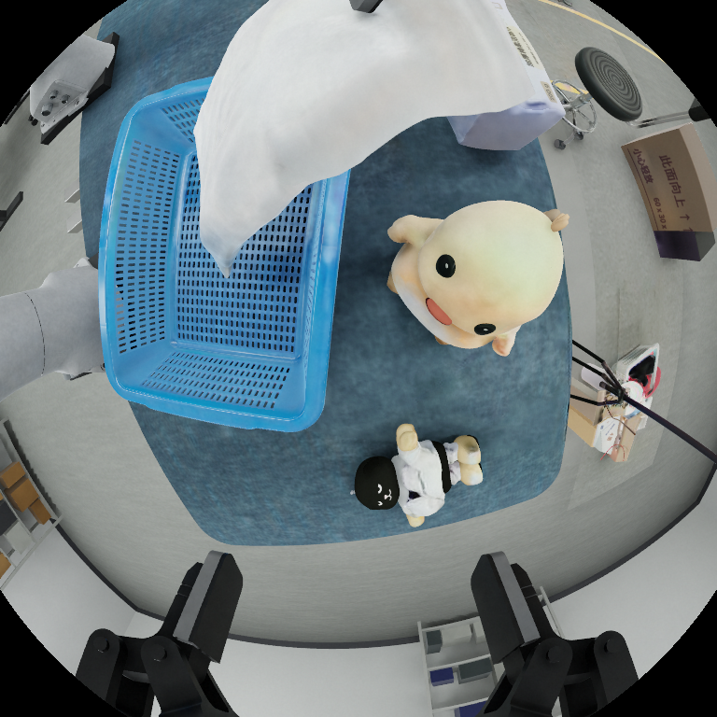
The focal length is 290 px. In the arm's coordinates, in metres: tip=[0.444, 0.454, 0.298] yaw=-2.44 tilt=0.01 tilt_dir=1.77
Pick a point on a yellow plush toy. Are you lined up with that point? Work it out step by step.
Yellow plush toy: at (480, 285)
Where the gripper would land: (359, 348)
Offset right in the image: about 0.072 m
Offset up in the image: about 0.088 m
Image right, in the arm's axes = (cos(yaw), sin(yaw)) = (cos(-2.44), sin(-2.44)) = (-0.764, -0.645)
Image up, in the arm's axes = (-sin(yaw), cos(yaw)) = (0.645, -0.764)
Move = offset right * image right + offset up * image up = 0.072 * (-0.764, -0.645) + 0.088 * (0.645, -0.764) = (0.002, -0.114) m
Goal = tip + move = (0.444, 0.454) + (0.002, -0.114) = (0.446, 0.340) m
Length of the move = sqrt(0.002^2 + (-0.114)^2) = 0.114 m
Lined up (within 0.02 m)? 0.114 >= 0.02, so no
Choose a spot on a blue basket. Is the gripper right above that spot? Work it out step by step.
Blue basket: at (318, 258)
Where the gripper would land: (359, 348)
Offset right in the image: about -0.032 m
Offset up in the image: about 0.105 m
Image right, in the arm's axes = (cos(yaw), sin(yaw)) = (cos(-2.44), sin(-2.44)) = (-0.764, -0.645)
Image up, in the arm's axes = (-sin(yaw), cos(yaw)) = (0.645, -0.764)
Move = offset right * image right + offset up * image up = -0.032 * (-0.764, -0.645) + 0.105 * (0.645, -0.764) = (0.092, -0.060) m
Goal = tip + move = (0.444, 0.454) + (0.092, -0.060) = (0.536, 0.394) m
Length of the move = sqrt(0.092^2 + (-0.060)^2) = 0.110 m
Lined up (within 0.02 m)? 0.110 >= 0.02, so no
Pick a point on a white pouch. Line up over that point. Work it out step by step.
White pouch: at (255, 131)
Where the gripper would land: (359, 348)
Offset right in the image: about -0.045 m
Offset up in the image: about 0.162 m
Image right, in the arm's axes = (cos(yaw), sin(yaw)) = (cos(-2.44), sin(-2.44)) = (-0.764, -0.645)
Image up, in the arm's axes = (-sin(yaw), cos(yaw)) = (0.645, -0.764)
Move = offset right * image right + offset up * image up = -0.045 * (-0.764, -0.645) + 0.162 * (0.645, -0.764) = (0.139, -0.095) m
Goal = tip + move = (0.444, 0.454) + (0.139, -0.095) = (0.583, 0.359) m
Length of the move = sqrt(0.139^2 + (-0.095)^2) = 0.168 m
Already lined up (within 0.02 m)? 0.168 >= 0.02, so no
